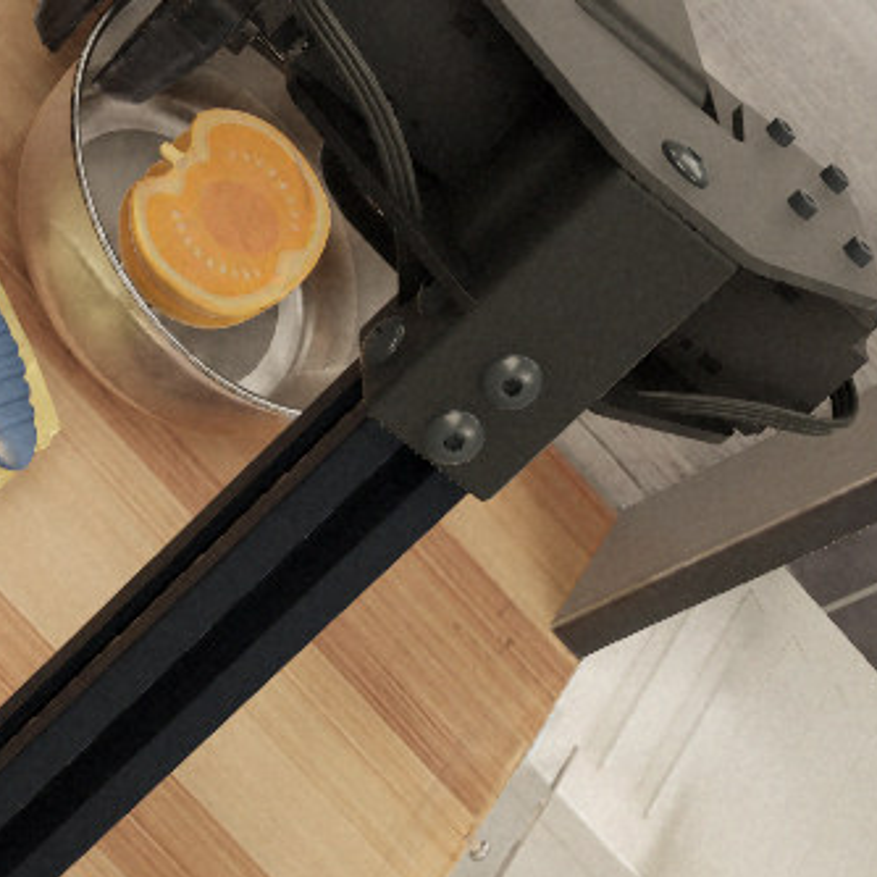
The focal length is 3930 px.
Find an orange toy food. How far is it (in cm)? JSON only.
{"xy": [187, 216], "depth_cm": 95.2}
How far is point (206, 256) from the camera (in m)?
0.950
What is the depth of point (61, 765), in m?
0.597
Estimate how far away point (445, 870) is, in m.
0.980
